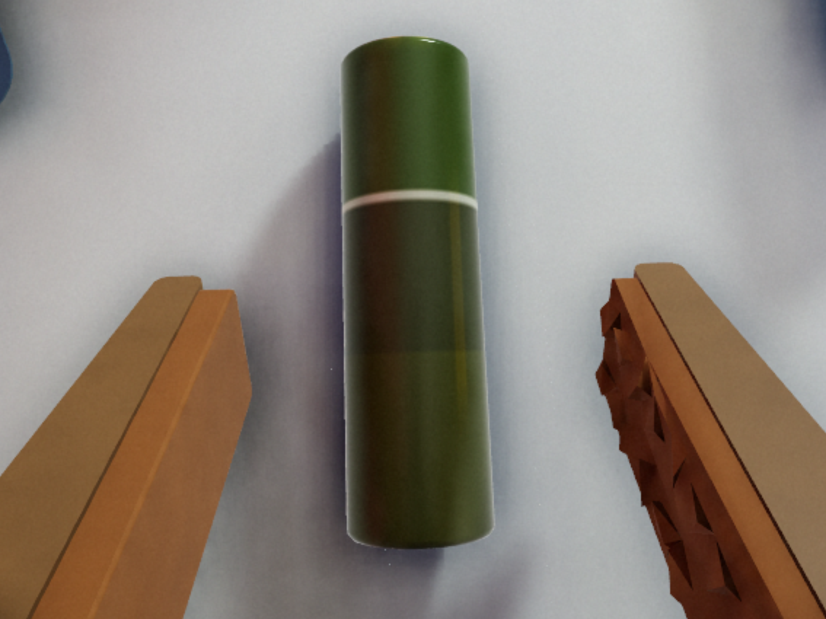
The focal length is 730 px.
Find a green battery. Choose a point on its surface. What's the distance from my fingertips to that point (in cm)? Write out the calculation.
Where the fingertips would meet: pixel (419, 337), depth ≈ 6.7 cm
Green battery: pixel (388, 326), depth ≈ 6.7 cm
Ahead = object depth − fingertip depth = 6.7 − 6.7 = 0.0 cm
Right of the fingertips ≈ -0.3 cm
Down from the fingertips ≈ -0.1 cm
Distance = √(ahead² + right² + down²) = √(0.0² + (-0.3)² + (-0.1)²) = 0.3 cm
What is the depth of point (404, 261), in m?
0.068
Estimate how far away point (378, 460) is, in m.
0.065
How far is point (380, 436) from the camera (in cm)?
6.5
